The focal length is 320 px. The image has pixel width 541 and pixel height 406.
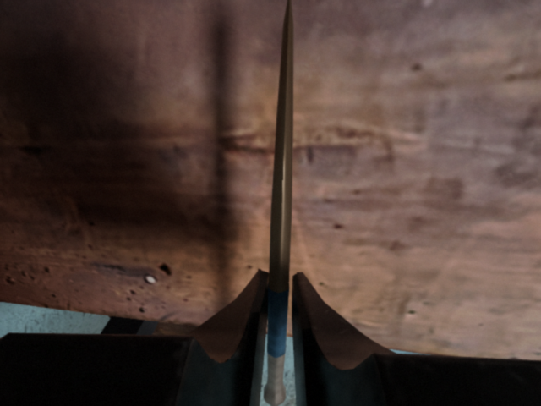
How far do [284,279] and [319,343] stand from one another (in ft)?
0.205

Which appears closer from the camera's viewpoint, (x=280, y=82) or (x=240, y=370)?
(x=240, y=370)

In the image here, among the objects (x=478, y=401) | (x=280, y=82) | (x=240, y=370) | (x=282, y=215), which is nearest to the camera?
(x=478, y=401)

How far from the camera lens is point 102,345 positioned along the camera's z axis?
0.031 m

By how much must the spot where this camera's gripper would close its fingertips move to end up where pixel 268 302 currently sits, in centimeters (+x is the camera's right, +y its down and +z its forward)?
(-0.5, 1.5, 0.3)

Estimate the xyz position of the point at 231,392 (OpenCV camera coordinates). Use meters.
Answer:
(-0.008, 0.036, 0.062)

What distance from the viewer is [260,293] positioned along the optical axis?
0.108 metres

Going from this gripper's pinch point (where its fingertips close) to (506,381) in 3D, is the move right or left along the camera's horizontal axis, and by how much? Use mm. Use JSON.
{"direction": "right", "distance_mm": 18}

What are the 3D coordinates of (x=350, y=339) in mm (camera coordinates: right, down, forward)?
(19, 32, 76)

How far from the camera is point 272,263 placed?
13.2 centimetres

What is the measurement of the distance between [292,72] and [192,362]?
0.086 m

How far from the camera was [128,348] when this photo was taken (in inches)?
1.22

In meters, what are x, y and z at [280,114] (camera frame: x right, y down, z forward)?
(0.003, -0.028, 0.102)

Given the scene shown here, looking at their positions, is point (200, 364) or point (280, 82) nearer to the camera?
point (200, 364)

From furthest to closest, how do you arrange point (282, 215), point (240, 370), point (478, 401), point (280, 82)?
point (282, 215) → point (280, 82) → point (240, 370) → point (478, 401)

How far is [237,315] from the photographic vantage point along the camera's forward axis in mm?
92

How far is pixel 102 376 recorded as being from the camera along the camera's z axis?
0.029 meters

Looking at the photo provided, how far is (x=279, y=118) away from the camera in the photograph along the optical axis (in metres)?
0.103

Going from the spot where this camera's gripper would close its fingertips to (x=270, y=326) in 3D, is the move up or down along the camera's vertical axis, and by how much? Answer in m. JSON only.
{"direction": "down", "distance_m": 0.028}

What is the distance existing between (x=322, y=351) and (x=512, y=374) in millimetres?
42

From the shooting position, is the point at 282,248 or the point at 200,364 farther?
the point at 282,248

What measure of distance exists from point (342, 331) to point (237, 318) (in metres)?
0.029

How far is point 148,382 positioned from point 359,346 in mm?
54

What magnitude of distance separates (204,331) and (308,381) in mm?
28

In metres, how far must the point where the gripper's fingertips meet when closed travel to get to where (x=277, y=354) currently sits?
0.047

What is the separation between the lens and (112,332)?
0.387m

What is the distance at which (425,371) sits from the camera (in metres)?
0.030
